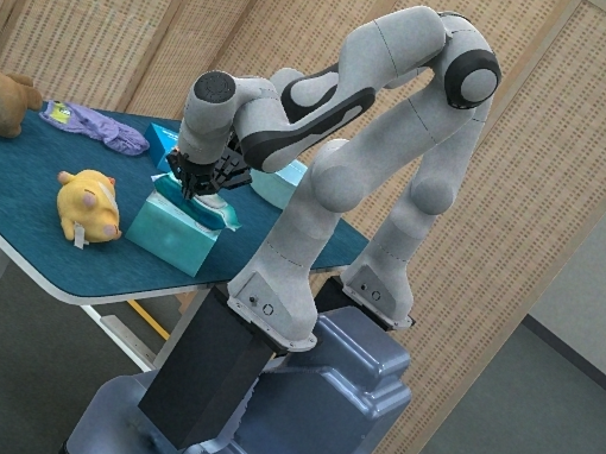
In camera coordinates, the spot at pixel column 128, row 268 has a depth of 1.72 m.
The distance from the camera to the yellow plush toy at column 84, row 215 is 1.66 m.
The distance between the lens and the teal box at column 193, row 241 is 1.81 m.
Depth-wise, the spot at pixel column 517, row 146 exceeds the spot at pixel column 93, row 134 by 0.68 m.
